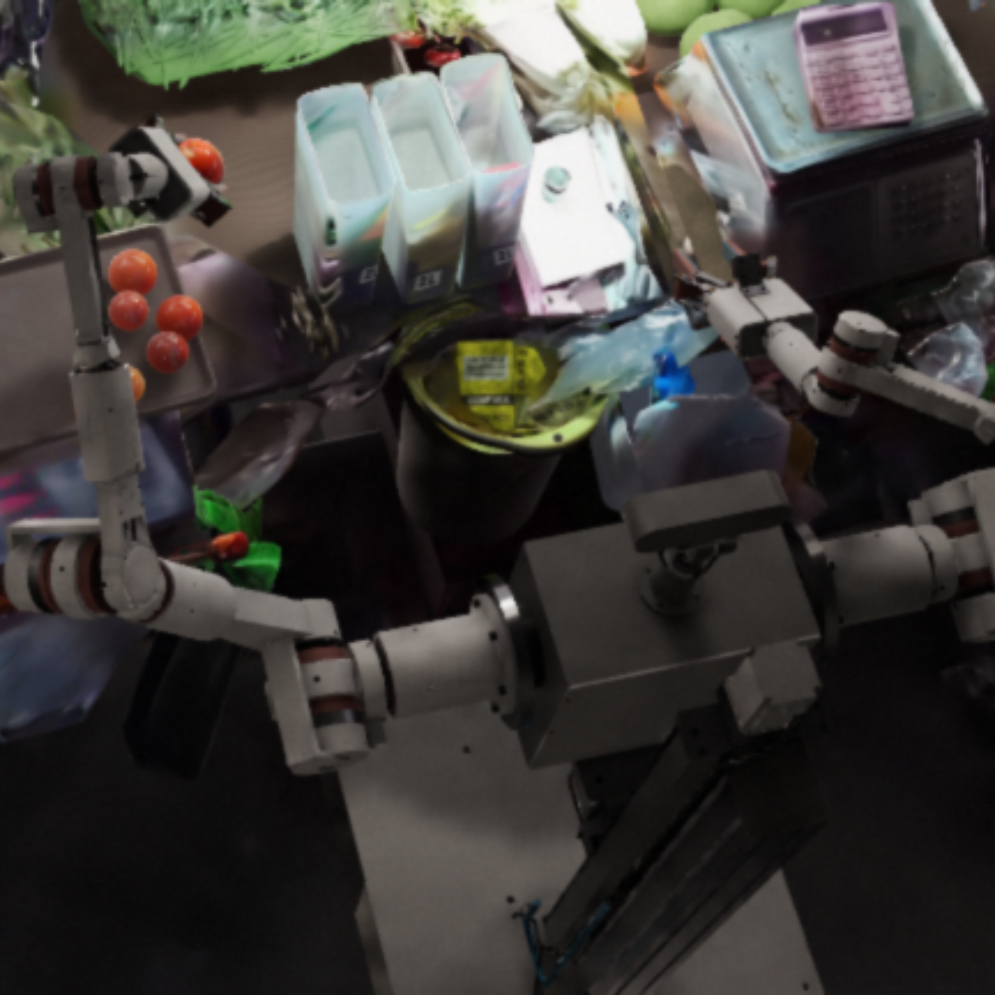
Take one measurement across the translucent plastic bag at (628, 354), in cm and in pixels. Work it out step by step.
Real span ~ 18.3 cm
Opposite edges: (548, 390), (690, 327)
Span in pixels = sqrt((690 - 548)**2 + (390 - 327)**2) = 155 px
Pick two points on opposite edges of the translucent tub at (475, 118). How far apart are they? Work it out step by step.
Real span ~ 27.9 cm
Opposite edges: (481, 55), (501, 280)
Span in pixels = sqrt((501 - 481)**2 + (280 - 55)**2) = 226 px
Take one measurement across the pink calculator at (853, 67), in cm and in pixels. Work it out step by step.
Real span ~ 11.3 cm
Opposite edges: (801, 76), (902, 59)
Span in pixels = sqrt((902 - 801)**2 + (76 - 59)**2) = 102 px
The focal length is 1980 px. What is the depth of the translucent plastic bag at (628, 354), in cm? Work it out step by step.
Depth = focal length * real span / span in pixels = 1980 * 18.3 / 155 = 233.8 cm
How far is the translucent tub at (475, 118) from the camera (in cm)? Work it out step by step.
Depth = focal length * real span / span in pixels = 1980 * 27.9 / 226 = 244.4 cm
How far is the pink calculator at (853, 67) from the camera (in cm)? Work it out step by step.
Depth = focal length * real span / span in pixels = 1980 * 11.3 / 102 = 219.4 cm
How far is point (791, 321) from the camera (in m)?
2.021
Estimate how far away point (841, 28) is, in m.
2.231
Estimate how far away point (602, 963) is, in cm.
246.4
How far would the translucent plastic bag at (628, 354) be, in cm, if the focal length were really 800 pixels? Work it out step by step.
Depth = focal length * real span / span in pixels = 800 * 18.3 / 155 = 94.5 cm
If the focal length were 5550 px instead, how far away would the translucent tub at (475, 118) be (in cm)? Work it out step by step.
Depth = focal length * real span / span in pixels = 5550 * 27.9 / 226 = 685.2 cm
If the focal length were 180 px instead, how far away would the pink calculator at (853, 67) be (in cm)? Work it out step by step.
Depth = focal length * real span / span in pixels = 180 * 11.3 / 102 = 19.9 cm
